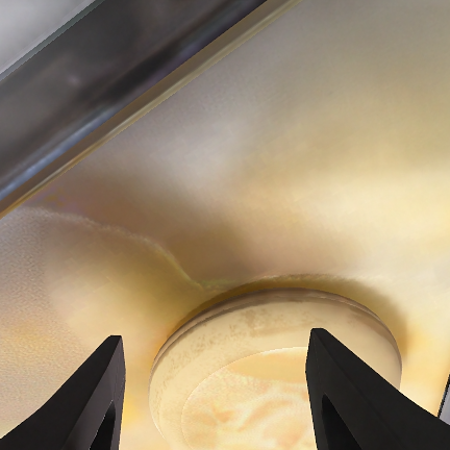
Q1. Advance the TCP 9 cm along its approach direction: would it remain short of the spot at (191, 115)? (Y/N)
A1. N

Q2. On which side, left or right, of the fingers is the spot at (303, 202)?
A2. I'm going with right.

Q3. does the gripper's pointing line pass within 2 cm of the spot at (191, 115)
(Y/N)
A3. N

